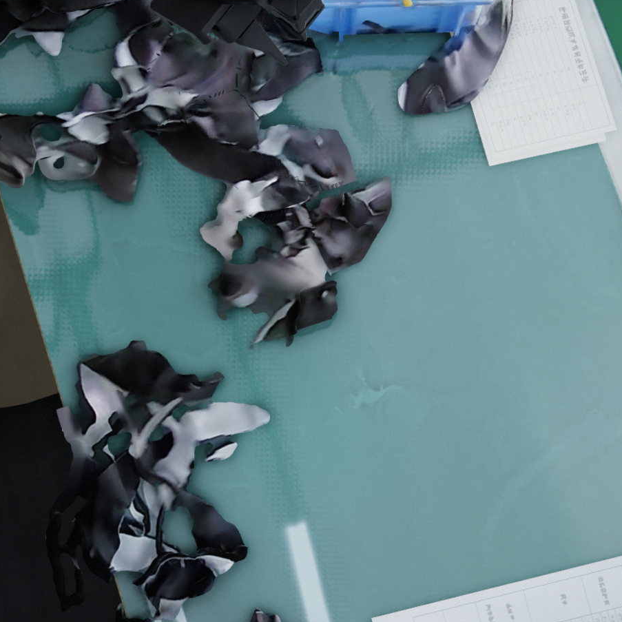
The distance from the camera to the printed paper sheet near (x=489, y=155) is ninety-eight centimetres.
The range from the camera to the printed job card near (x=540, y=48) is one hundred centimetres.
The extra depth of point (x=38, y=597) over point (x=105, y=495) is fifty centimetres.
Point (x=534, y=131) has a depth from the camera of ninety-nine centimetres.
Point (x=174, y=499) appears at a camera distance of ninety-two centimetres.
Of point (x=136, y=107) and point (x=1, y=453), the one nearer the lens is point (x=136, y=107).
Point (x=178, y=570) sits ninety-one centimetres from the camera.
The Euclidean distance from the printed job card near (x=540, y=48) to the printed paper sheet near (x=489, y=155) measures eleven centimetres.
